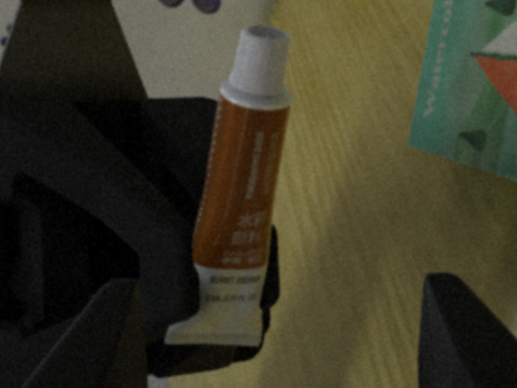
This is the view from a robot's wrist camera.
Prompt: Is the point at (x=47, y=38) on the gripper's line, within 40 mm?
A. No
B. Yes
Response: A

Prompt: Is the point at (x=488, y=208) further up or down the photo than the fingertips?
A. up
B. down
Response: A

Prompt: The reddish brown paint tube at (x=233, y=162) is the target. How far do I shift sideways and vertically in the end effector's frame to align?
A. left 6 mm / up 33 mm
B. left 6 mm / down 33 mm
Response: B

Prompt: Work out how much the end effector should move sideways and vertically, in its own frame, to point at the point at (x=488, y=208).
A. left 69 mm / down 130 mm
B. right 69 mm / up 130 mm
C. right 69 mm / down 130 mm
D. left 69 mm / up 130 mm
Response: C

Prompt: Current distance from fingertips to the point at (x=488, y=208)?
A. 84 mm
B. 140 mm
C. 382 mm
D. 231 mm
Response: D

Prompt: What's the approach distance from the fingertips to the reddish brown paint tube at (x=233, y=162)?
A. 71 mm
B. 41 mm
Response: A

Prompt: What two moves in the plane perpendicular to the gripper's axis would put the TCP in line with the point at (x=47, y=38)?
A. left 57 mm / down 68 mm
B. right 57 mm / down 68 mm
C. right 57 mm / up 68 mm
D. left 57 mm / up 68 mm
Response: A

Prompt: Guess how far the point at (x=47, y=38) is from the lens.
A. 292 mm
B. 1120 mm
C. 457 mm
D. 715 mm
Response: A

